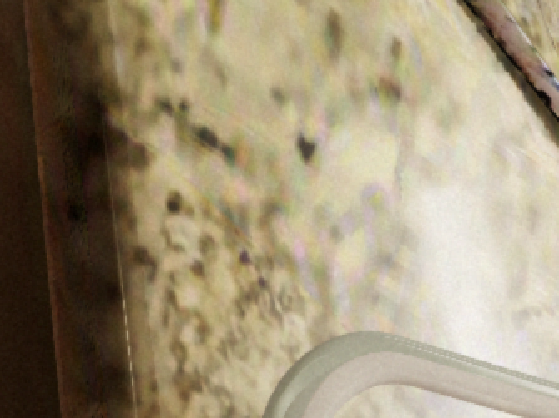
Out of the metal utensil seen at (506, 29) and the spot at (234, 82), which is closer in?
A) the metal utensil seen at (506, 29) B) the spot at (234, 82)
B) the spot at (234, 82)
Out of the spot at (52, 162) and the spot at (15, 107), which is closer in?
A) the spot at (52, 162) B) the spot at (15, 107)
A) the spot at (52, 162)
Out of the spot at (189, 343) and the spot at (434, 207), which is closer in?
A) the spot at (189, 343) B) the spot at (434, 207)
A) the spot at (189, 343)
Out of the spot at (5, 4) and the spot at (326, 270), which is closer in?
A) the spot at (326, 270) B) the spot at (5, 4)
A) the spot at (326, 270)
How far does the spot at (326, 270) sit from the metal utensil seen at (506, 29)?
A) 11.4 cm B) 23.6 cm
A) 11.4 cm
